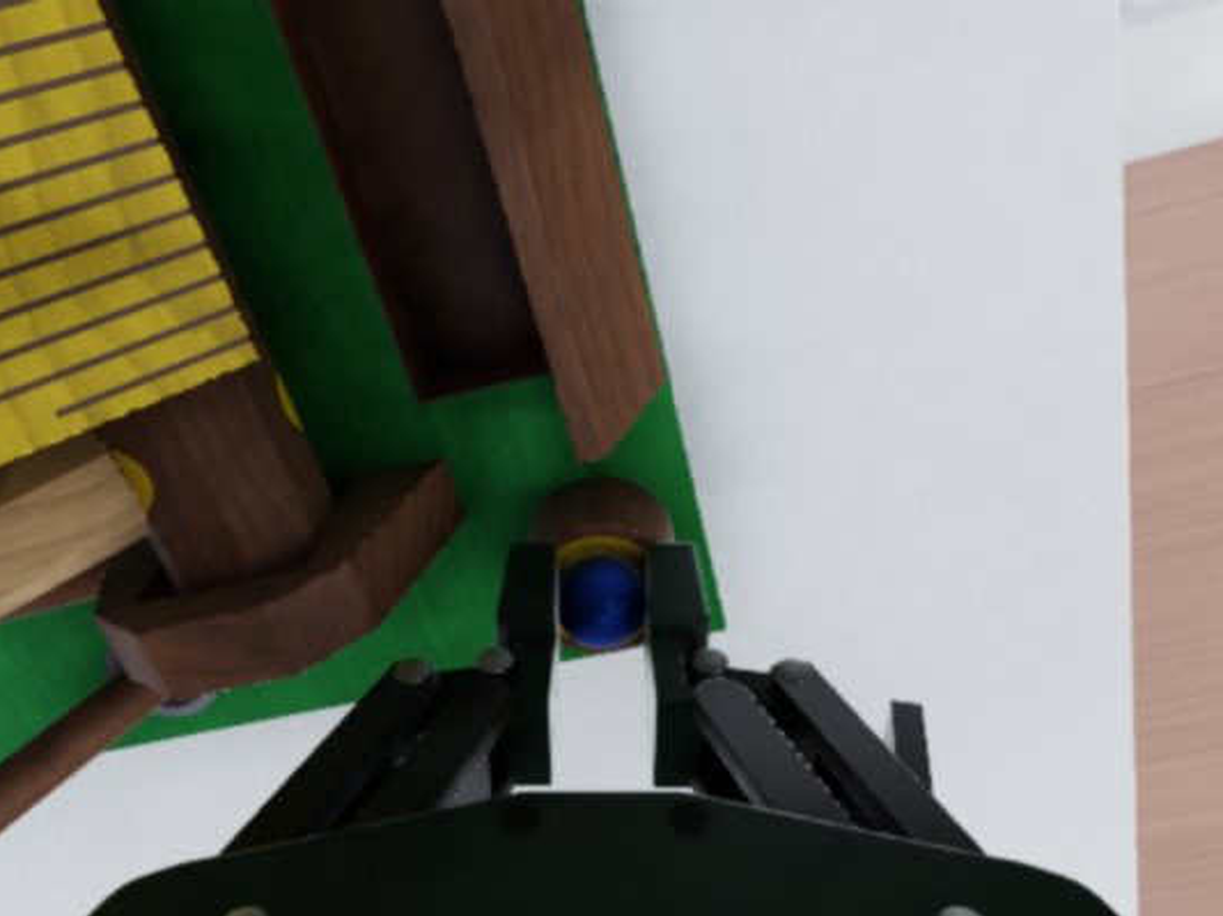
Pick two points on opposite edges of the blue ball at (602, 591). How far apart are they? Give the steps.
Physical size ≈ 1.3 cm
Endpoints: (602, 553), (602, 646)
Size in the image = 646 - 553 = 93 px
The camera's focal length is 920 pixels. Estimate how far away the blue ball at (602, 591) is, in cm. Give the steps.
Distance = focal length * physical size / size in the image = 920 * 1.3 / 93 = 12.9 cm
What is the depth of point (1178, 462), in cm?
100.1
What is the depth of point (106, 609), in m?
0.13
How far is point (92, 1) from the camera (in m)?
0.10
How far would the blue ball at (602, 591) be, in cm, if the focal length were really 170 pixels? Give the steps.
Distance = focal length * physical size / size in the image = 170 * 1.3 / 93 = 2.4 cm
